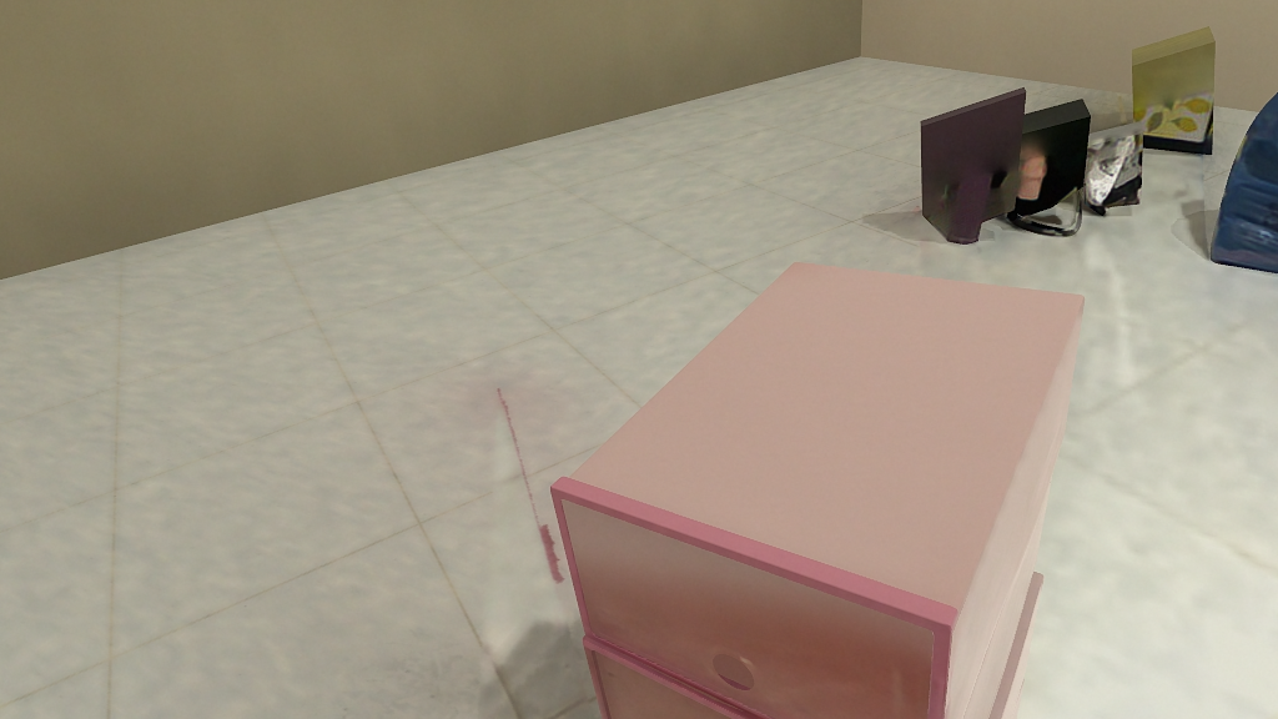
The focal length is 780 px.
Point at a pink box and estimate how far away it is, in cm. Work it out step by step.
Location: (810, 433)
Edge pixels: (579, 467), (1037, 520)
Apparent span = sqrt((1037 - 579)^2 + (520 - 467)^2) = 461 px
Physical span ≈ 25.4 cm
Depth = focal length * physical span / apparent span = 780 * 25.4 / 461 = 43.0 cm
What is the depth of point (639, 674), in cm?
45.1
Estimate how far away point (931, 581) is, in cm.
32.2
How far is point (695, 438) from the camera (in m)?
0.431
